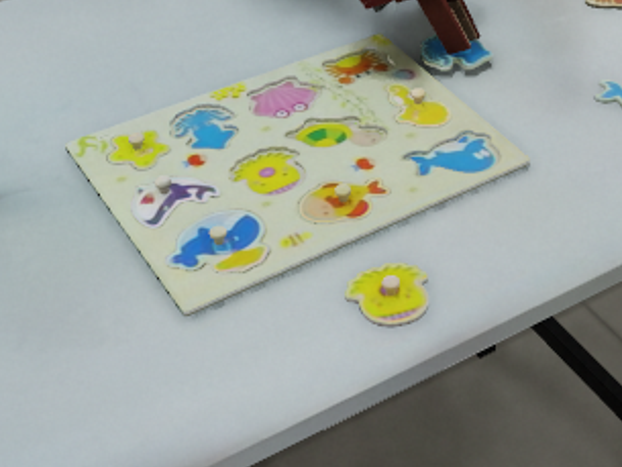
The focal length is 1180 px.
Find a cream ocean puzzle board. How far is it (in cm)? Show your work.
Pixel: (351, 131)
Edge pixels: (124, 231), (446, 88)
Apparent size = √((446 - 124)² + (231 - 88)²) = 352 px
Actual size ≈ 29.4 cm
Distance = focal length × actual size / apparent size = 1180 × 29.4 / 352 = 98.6 cm
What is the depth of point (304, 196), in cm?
88.9
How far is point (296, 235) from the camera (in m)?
0.85
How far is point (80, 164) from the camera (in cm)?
91.7
